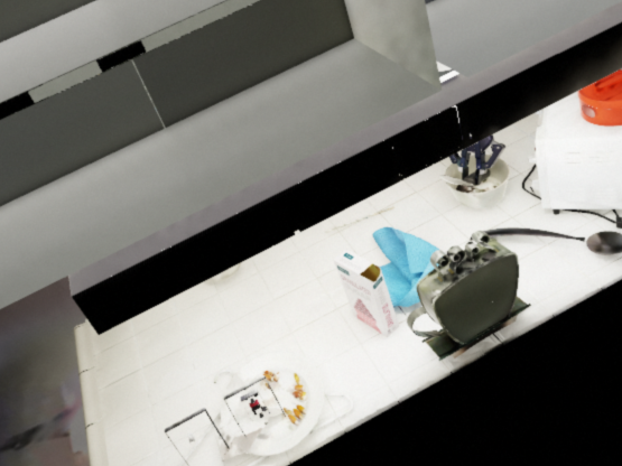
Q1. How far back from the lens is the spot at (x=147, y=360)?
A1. 1.43 m

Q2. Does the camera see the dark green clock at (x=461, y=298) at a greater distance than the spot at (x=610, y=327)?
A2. no

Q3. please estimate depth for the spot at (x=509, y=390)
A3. 1.33 m

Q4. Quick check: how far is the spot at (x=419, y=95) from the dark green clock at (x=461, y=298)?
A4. 0.41 m

